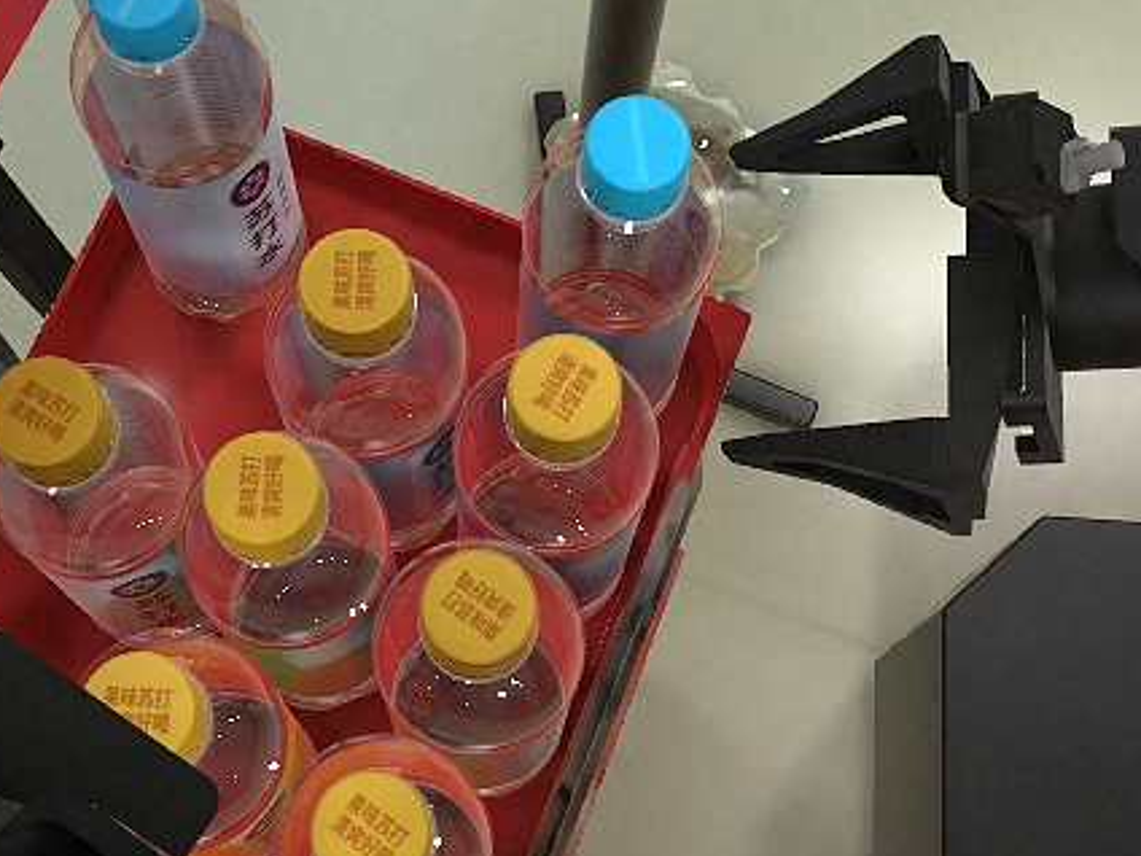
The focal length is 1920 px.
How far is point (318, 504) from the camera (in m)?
0.49
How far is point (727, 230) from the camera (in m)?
1.43
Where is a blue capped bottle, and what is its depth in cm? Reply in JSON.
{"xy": [187, 165], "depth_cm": 57.5}
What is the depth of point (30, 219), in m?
0.77
